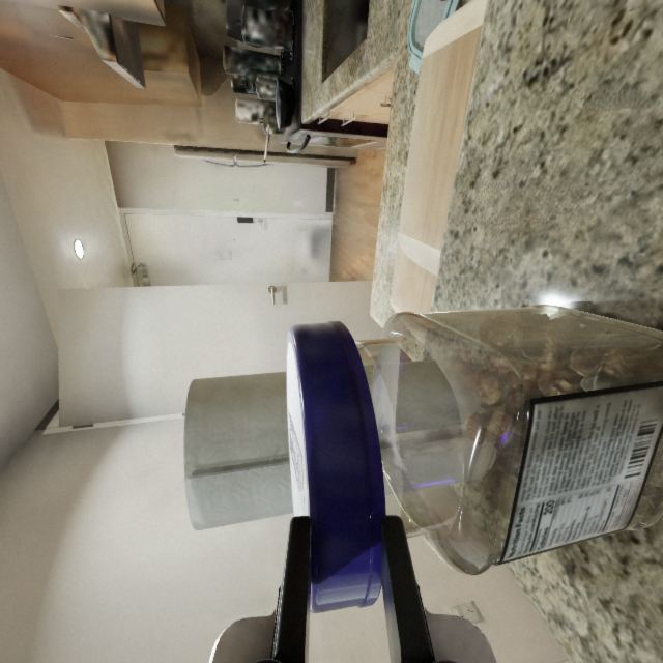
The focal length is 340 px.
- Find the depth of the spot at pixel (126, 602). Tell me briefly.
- Maybe 128.0 cm.
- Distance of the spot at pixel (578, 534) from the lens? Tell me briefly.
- Maybe 17.4 cm.
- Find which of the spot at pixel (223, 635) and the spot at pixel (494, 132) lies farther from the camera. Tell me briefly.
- Farther: the spot at pixel (494, 132)
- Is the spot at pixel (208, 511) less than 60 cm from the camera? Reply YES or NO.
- YES
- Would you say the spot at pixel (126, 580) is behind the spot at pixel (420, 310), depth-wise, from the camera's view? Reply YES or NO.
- YES
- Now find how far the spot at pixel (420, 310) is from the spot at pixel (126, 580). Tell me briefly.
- Straight line: 159.8 cm.
